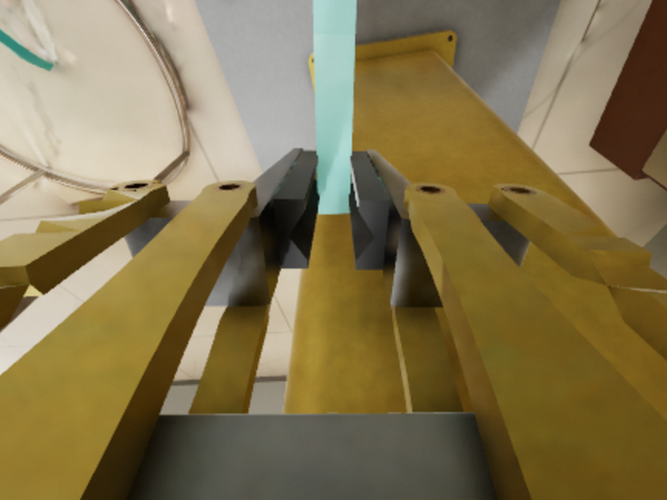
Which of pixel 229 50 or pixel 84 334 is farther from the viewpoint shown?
pixel 229 50

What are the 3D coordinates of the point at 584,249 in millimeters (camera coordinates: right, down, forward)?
(32, 0, 33)

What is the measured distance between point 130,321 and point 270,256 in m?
0.04

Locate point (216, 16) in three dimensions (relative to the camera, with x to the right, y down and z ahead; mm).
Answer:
(-145, -295, 347)

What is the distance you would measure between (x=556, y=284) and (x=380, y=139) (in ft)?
0.50

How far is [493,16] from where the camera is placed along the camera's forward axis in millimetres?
336

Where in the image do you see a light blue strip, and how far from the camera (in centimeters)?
[335,19], 9.4 centimeters

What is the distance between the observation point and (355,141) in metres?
0.21

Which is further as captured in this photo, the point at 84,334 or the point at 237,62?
the point at 237,62

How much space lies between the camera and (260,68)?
388mm

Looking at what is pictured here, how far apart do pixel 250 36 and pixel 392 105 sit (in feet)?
0.81

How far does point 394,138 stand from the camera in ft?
0.69

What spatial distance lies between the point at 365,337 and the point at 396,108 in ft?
0.71

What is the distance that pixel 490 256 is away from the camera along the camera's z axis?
32 mm

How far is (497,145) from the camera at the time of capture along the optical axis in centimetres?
18.0

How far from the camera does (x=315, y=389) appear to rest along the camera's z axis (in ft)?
0.32

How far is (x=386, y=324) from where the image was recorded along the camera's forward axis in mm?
108

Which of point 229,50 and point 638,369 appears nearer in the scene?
point 638,369
